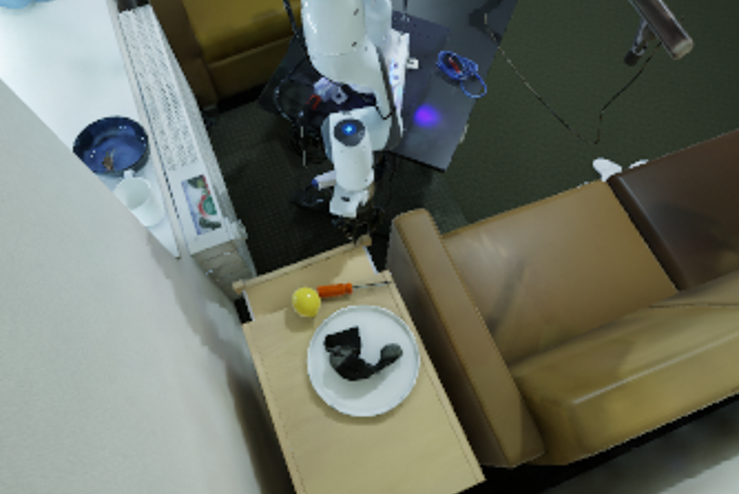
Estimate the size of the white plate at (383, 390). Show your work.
Real size ≈ 26.9 cm
Edge pixels: (307, 361), (420, 361)
Size in the image = 420 − 307 = 113 px
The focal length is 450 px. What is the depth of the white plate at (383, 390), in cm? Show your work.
Depth = focal length × real size ÷ size in the image = 450 × 26.9 ÷ 113 = 107.1 cm
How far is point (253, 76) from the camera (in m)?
2.110
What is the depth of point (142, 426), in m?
0.619
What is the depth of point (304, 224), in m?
2.022
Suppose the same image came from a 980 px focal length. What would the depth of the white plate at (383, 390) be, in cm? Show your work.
Depth = focal length × real size ÷ size in the image = 980 × 26.9 ÷ 113 = 233.3 cm
